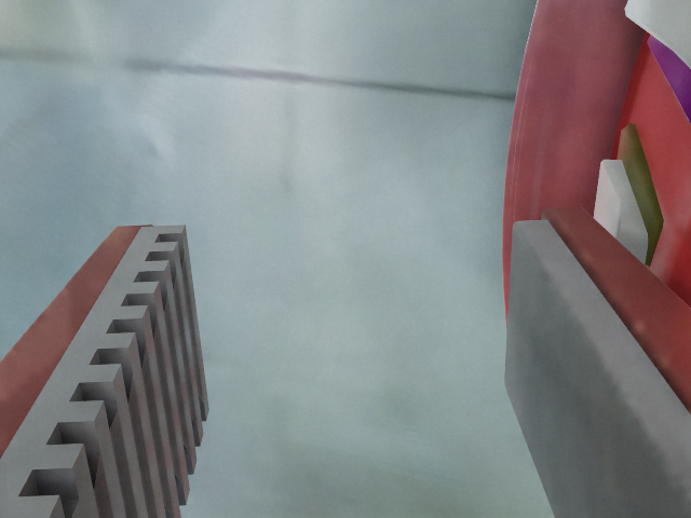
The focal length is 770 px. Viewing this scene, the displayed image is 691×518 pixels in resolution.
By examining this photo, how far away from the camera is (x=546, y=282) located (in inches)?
2.36

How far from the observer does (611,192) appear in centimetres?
7.6

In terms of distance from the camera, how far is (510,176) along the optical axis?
0.305ft

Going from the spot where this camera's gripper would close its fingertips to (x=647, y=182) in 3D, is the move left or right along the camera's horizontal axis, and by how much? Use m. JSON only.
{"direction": "right", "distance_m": 0.026}

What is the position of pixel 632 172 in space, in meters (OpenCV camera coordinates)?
(0.028, -0.008, 0.075)

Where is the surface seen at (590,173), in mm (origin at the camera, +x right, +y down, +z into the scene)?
(29, -10, 92)

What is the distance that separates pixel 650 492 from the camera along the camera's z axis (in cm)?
4.1

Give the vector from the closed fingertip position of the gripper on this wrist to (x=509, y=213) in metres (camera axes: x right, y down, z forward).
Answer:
(0.019, -0.011, 0.020)

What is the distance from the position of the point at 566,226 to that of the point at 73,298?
41 mm

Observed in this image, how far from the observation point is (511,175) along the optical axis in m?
0.093

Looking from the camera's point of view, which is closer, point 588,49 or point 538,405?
point 538,405

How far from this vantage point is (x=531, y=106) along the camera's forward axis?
0.089 metres

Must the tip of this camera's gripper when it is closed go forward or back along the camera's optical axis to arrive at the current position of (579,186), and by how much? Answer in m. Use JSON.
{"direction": "forward", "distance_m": 0.018}

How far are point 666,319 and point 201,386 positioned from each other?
43 millimetres

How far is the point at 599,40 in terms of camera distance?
0.277 ft

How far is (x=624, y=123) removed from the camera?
0.284 feet

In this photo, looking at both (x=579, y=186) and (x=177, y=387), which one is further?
(x=579, y=186)

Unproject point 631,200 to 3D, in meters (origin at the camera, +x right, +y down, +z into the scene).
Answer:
(0.027, -0.005, 0.072)

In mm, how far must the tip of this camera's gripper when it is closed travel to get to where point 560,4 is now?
40

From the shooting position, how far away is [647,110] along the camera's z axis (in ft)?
0.251

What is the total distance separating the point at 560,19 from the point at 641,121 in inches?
0.59

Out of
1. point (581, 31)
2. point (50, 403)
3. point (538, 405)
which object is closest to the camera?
point (50, 403)

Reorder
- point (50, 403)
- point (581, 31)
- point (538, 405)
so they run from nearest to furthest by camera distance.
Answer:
point (50, 403)
point (538, 405)
point (581, 31)

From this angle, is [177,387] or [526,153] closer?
[177,387]

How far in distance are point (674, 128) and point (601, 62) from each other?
24mm

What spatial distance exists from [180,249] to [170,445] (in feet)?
0.056
